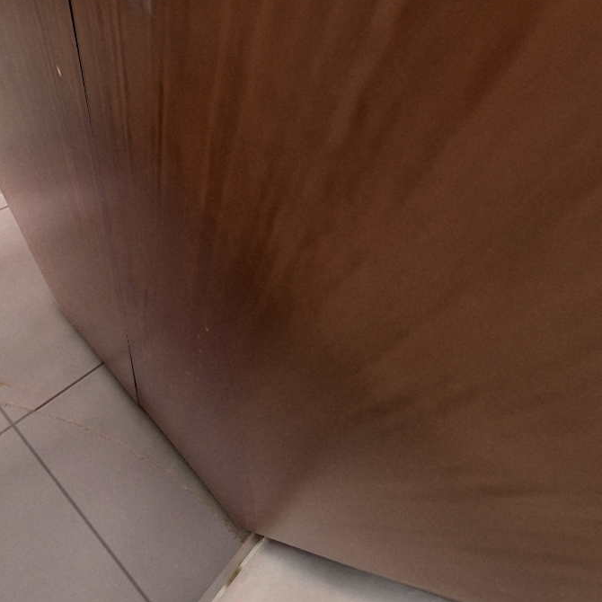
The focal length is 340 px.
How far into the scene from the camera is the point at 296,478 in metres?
0.307

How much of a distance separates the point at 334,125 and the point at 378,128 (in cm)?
1.4

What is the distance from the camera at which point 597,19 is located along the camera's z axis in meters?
0.071

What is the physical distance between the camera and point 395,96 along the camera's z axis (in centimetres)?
9.4

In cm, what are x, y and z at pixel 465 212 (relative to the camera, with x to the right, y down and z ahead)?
(4.1, -2.3, 10.0)

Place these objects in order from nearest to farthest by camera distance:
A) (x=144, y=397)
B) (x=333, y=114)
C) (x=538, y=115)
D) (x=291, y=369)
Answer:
(x=538, y=115)
(x=333, y=114)
(x=291, y=369)
(x=144, y=397)

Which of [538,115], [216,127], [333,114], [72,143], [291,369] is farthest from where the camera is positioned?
[72,143]

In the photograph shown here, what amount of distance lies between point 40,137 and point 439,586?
1.498 ft

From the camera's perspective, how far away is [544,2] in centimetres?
7.3

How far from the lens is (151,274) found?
26.7 cm

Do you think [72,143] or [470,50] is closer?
[470,50]

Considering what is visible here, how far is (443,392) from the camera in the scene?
140 mm

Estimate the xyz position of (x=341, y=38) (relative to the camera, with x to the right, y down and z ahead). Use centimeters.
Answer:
(0.9, -6.8, 9.4)

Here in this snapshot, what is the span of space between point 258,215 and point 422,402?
0.341ft

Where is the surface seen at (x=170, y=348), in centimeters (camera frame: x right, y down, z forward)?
(-14.3, 5.1, 34.6)

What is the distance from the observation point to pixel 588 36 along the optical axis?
72 millimetres

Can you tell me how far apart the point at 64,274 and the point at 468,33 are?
64.3cm

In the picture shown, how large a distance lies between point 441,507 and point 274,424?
12.6 centimetres

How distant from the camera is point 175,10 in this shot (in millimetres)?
119

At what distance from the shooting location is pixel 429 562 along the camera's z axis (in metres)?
0.228

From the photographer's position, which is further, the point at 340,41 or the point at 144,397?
the point at 144,397

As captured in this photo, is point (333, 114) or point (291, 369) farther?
point (291, 369)

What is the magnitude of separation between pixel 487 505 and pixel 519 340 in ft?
0.306
